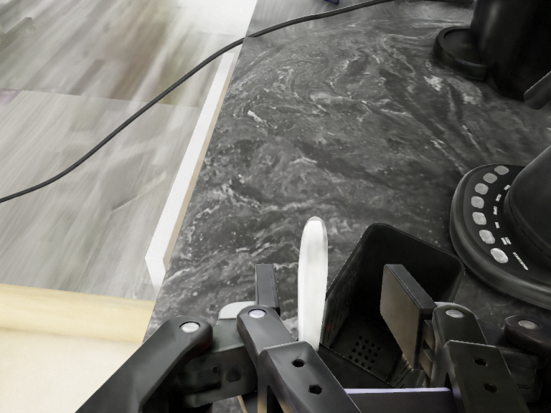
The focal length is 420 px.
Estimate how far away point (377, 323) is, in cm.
32.8
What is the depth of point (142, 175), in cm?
168.2
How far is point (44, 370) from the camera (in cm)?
45.0
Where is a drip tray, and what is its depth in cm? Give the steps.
Pixel: (458, 43)
Edge pixels: (439, 64), (478, 47)
Span in pixels = √((478 − 439)² + (64 − 47)²) = 43 px
Real span ≈ 6.7 cm
Distance from the camera = focal length × real span / span in pixels = 420 × 6.7 / 43 = 65.4 cm
